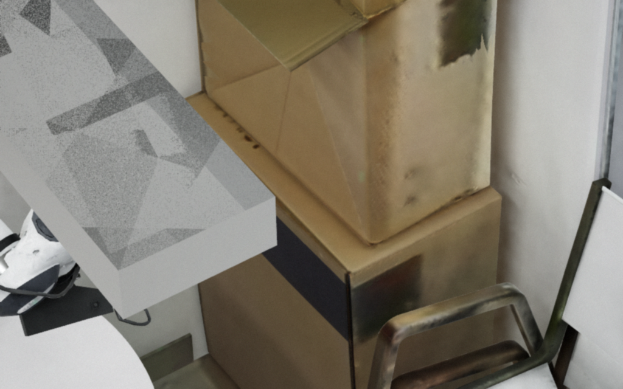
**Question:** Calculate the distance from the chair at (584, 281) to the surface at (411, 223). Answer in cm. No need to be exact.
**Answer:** 32 centimeters

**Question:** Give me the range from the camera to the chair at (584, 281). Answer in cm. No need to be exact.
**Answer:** 443 centimeters

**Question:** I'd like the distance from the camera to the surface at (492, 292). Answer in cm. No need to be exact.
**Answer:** 440 centimeters

